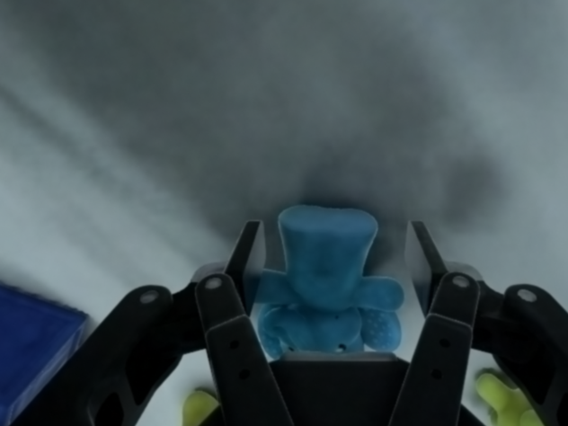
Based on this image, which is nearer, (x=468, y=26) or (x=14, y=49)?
(x=468, y=26)

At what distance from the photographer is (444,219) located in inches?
6.46

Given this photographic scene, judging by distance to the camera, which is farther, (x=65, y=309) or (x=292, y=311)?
(x=65, y=309)

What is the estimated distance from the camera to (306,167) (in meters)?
0.162

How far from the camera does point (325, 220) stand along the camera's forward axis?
15.5 centimetres

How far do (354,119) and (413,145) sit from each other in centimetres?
3.1

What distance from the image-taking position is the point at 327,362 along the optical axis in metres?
0.090

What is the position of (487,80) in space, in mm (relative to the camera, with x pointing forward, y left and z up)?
(129, -89, 57)

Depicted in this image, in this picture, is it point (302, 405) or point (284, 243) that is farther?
point (284, 243)

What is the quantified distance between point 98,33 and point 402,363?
16.8 centimetres

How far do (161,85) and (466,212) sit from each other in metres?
0.157

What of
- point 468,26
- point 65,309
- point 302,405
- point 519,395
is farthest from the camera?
point 65,309

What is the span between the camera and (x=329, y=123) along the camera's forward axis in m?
0.150

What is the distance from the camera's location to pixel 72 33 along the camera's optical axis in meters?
0.149

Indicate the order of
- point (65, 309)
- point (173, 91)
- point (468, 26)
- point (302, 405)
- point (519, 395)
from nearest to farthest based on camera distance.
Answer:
point (302, 405)
point (468, 26)
point (173, 91)
point (519, 395)
point (65, 309)

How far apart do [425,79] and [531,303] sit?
93 mm

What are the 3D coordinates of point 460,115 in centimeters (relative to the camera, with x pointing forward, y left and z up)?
(13.8, -8.0, 4.4)

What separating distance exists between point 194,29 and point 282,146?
6.2 cm

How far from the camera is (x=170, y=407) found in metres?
0.262

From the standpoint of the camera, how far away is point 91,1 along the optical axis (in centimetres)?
14.1

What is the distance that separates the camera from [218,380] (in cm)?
8.2

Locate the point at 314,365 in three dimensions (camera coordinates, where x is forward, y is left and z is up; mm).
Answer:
(90, -9, -37)
